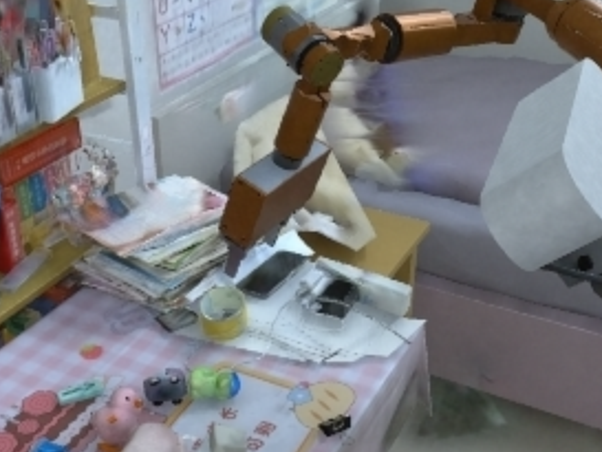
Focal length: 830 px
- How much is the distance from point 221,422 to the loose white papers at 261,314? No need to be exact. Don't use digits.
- Twenty-five centimetres
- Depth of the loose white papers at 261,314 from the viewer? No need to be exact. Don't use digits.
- One hundred thirty-nine centimetres
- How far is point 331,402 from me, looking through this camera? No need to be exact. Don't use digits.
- One hundred twenty-three centimetres
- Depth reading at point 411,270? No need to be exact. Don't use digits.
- Two hundred one centimetres
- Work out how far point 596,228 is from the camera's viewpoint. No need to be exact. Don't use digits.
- Thirty-five centimetres
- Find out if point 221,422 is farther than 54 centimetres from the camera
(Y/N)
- Y
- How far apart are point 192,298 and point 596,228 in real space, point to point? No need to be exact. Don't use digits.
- One hundred twelve centimetres
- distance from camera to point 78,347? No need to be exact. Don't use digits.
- One hundred thirty-three centimetres
